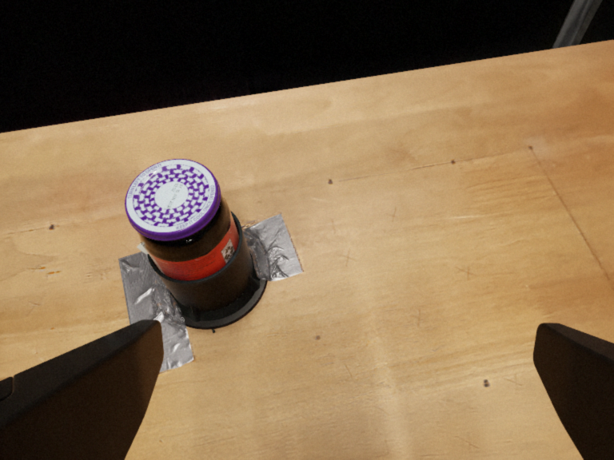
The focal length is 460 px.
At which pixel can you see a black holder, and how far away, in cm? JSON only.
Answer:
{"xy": [201, 307], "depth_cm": 40.2}

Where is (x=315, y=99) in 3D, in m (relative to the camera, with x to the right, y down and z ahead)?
(0.010, -0.157, 0.555)

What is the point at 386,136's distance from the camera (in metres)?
0.521

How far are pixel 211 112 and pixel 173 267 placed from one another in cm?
26.6

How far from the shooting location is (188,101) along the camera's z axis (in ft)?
2.733

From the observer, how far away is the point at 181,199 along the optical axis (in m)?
0.323

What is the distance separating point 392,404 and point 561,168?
12.13 inches

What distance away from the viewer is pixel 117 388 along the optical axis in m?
0.086

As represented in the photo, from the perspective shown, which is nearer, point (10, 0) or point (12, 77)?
point (10, 0)

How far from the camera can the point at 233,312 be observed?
16.35 inches

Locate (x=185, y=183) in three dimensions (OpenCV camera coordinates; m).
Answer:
(-0.087, -0.033, 0.331)

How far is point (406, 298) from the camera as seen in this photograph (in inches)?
16.54

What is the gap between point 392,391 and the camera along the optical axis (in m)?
0.379

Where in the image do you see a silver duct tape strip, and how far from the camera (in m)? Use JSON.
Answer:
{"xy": [269, 264], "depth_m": 0.442}

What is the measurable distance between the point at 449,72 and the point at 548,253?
25.9 cm

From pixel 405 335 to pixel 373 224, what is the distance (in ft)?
0.379

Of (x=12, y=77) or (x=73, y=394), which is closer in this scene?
(x=73, y=394)

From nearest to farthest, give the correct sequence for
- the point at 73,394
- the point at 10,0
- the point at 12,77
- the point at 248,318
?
1. the point at 73,394
2. the point at 248,318
3. the point at 10,0
4. the point at 12,77

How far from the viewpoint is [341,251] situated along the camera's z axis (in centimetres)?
44.7
